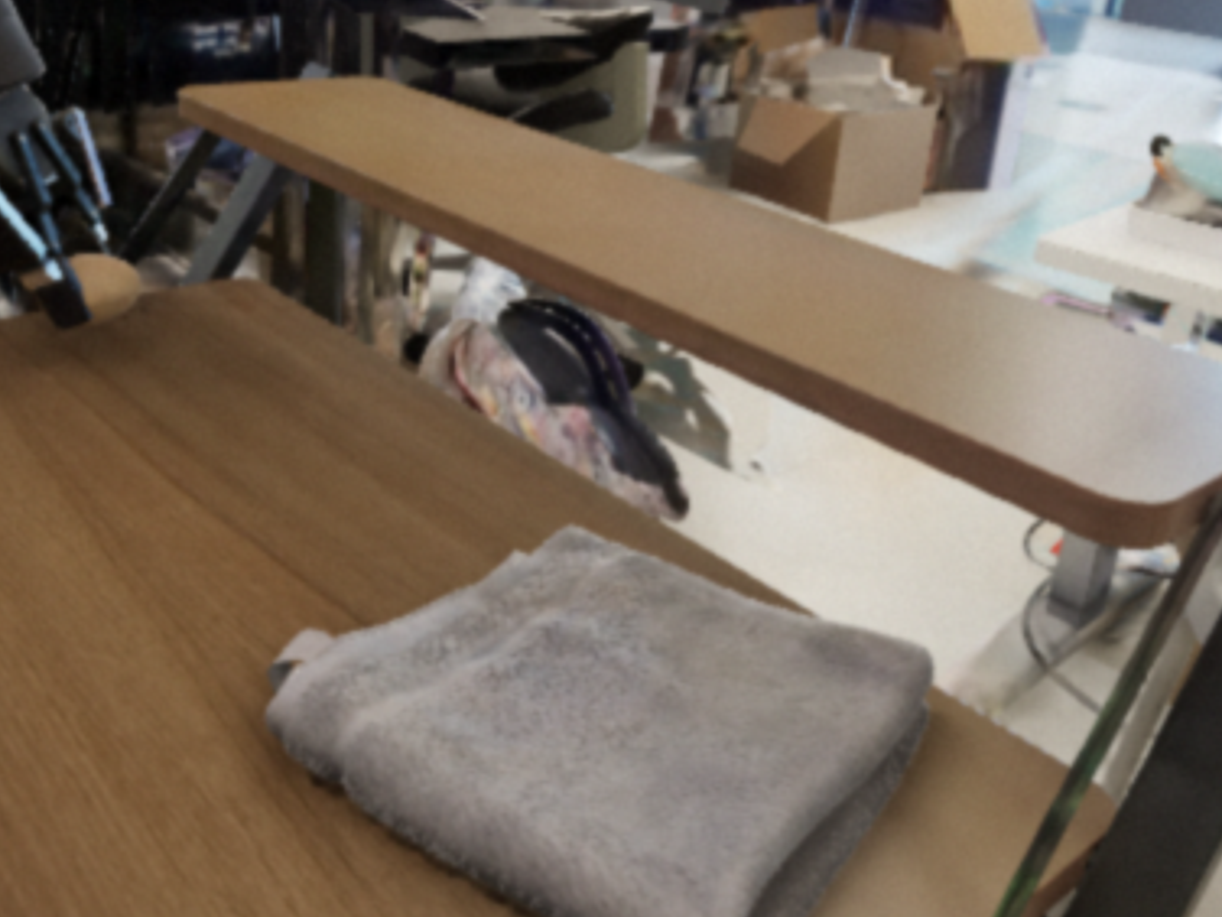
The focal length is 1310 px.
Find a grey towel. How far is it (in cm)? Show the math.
Pixel: (674, 713)
Endpoints: (419, 609), (856, 851)
Size in the image = √((856 − 419)² + (851 − 609)²) = 500 px
Real size ≈ 17.6 cm
Depth = focal length × real size ÷ size in the image = 1310 × 17.6 ÷ 500 = 46.1 cm
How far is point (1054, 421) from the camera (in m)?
0.42
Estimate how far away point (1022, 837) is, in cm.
42.7
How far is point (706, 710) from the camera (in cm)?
43.5
